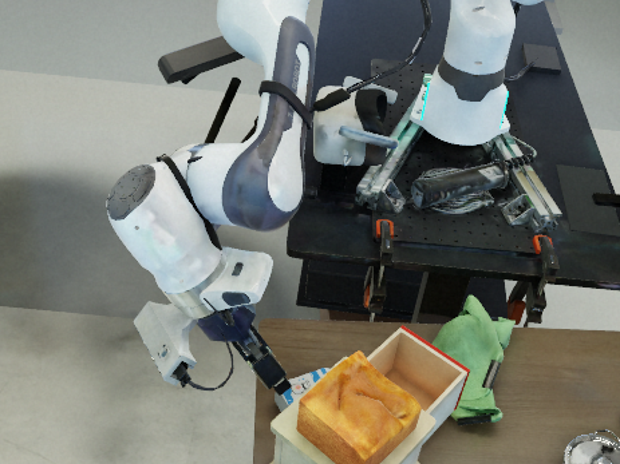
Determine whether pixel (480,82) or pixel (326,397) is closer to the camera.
pixel (326,397)
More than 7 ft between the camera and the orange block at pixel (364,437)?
Nope.
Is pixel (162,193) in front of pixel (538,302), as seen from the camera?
Yep.
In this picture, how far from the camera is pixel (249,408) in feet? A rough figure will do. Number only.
6
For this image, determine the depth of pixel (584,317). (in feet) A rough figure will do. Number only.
7
